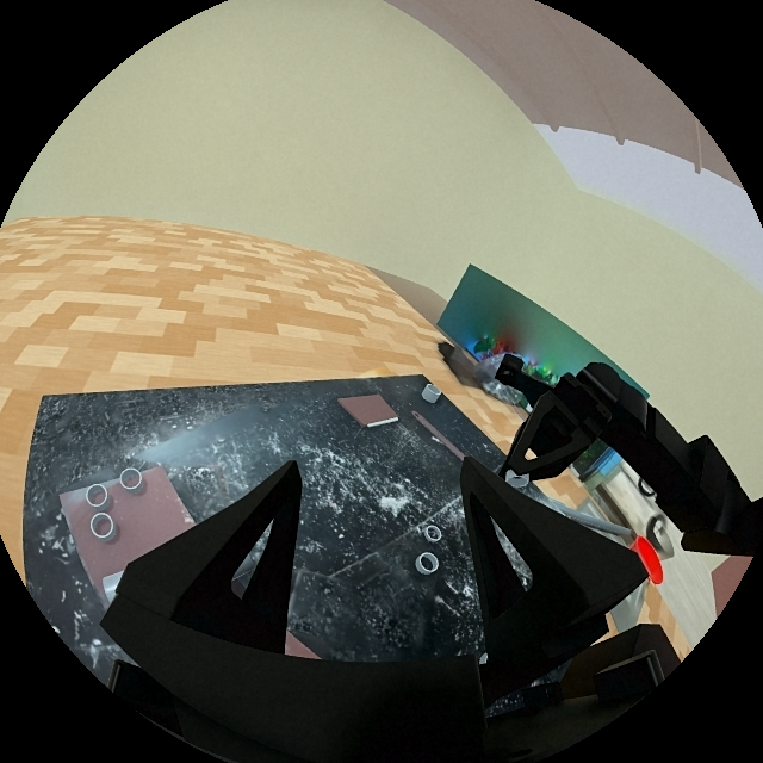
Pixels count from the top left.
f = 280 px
left or right of the gripper, the reddish-brown rectangular plate seen at column 366, row 414?
Answer:
Left, as far as I can tell.
How far should the hand move laterally to line up with the point at column 688, row 459?
Answer:
Around 38.5 centimetres right.
Please give the three-axis offset from the jaws to the point at column 121, row 496.
Answer:
20.4 centimetres left, 6.4 centimetres down and 0.7 centimetres forward, gripper frame.
Which way, and how far, should the hand shift sideways to be centered on the point at column 593, row 376?
Answer:
23.6 centimetres right or so.
